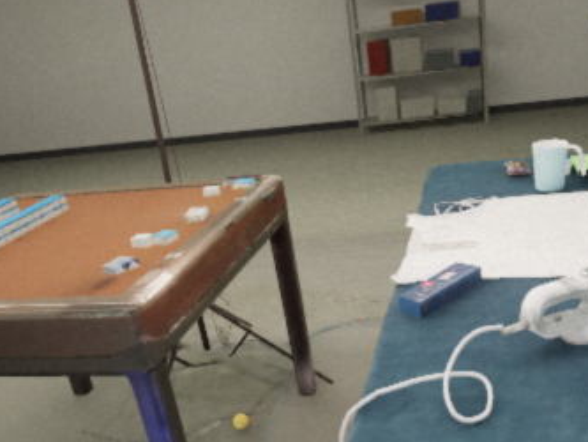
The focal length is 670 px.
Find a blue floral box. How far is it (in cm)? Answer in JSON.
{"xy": [451, 283], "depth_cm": 105.2}
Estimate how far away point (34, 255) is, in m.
1.635
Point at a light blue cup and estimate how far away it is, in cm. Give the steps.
Pixel: (553, 161)
Edges: (559, 139), (559, 188)
Size in pixels = 188 - 139 = 49 px
Real size ≈ 11.3 cm
Distance = focal length · real size / size in pixels = 670 · 11.3 / 49 = 154.5 cm
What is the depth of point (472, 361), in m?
0.886
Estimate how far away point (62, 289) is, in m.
1.400
